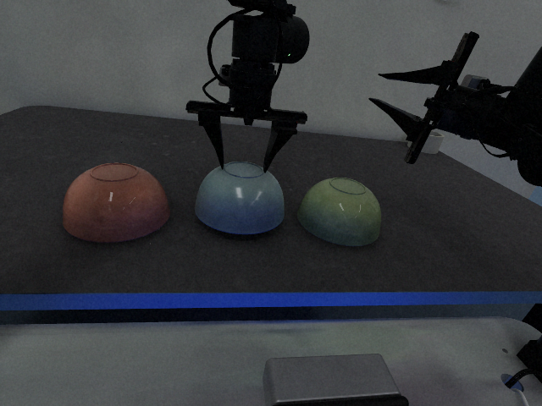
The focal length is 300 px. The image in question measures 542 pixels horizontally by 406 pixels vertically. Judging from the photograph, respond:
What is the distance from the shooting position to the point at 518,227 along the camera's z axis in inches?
24.42

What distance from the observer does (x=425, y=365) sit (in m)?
0.302

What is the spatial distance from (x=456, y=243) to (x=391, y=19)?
76.6 cm

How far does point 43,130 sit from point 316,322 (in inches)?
30.91

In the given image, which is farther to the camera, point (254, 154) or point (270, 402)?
point (254, 154)

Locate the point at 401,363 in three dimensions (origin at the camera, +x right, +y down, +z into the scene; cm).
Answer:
(13.3, 16.3, 30.0)

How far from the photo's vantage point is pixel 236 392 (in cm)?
25.3

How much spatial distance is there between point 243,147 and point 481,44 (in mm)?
897

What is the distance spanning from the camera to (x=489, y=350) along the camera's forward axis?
33.0cm

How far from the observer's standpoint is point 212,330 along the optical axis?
1.000 ft

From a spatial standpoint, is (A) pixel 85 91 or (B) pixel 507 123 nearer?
(B) pixel 507 123

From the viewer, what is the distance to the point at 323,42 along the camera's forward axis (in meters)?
0.937

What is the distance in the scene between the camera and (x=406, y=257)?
1.531 ft

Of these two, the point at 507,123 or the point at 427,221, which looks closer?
the point at 507,123

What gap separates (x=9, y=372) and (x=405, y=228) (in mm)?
560

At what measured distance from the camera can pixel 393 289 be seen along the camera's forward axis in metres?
0.397

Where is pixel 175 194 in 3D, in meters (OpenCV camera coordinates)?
(-0.174, -0.016, 0.541)
